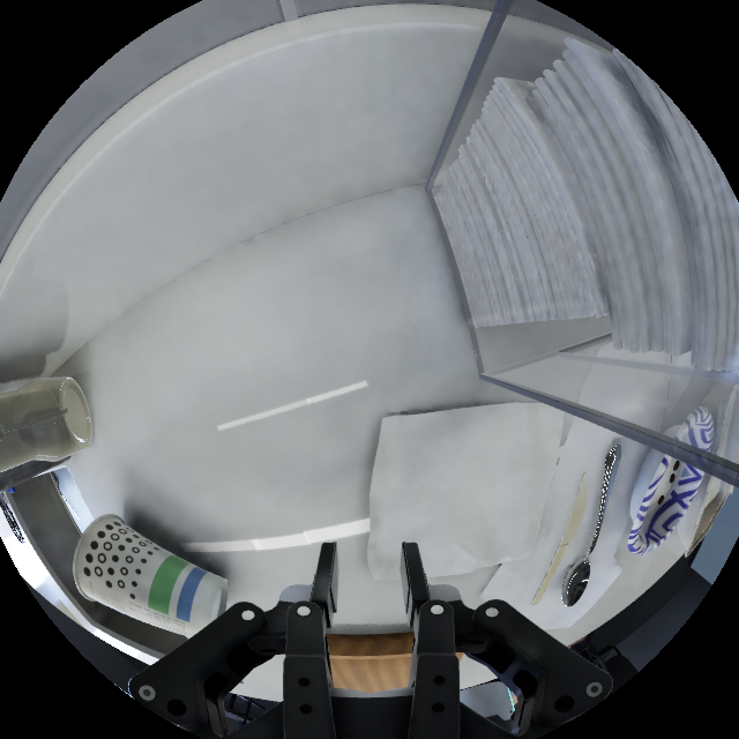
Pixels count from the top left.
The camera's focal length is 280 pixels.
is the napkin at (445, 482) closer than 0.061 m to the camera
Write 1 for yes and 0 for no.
0
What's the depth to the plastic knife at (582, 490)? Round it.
Approximately 0.15 m
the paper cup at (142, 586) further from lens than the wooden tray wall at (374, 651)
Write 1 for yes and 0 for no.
0
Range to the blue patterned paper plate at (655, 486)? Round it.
Approximately 0.12 m
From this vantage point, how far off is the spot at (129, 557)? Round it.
Approximately 0.11 m
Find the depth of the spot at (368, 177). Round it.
Approximately 0.11 m
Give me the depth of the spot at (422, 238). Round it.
Approximately 0.14 m
